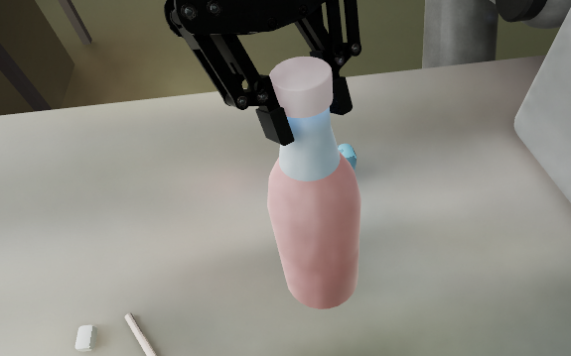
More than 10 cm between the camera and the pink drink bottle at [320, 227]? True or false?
True
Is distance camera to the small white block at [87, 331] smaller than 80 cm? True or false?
True
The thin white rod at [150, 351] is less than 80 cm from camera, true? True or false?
True
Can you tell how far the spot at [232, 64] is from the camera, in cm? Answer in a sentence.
That's 16.9 cm.
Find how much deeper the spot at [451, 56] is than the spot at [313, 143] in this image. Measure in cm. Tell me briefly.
69.9 cm behind.
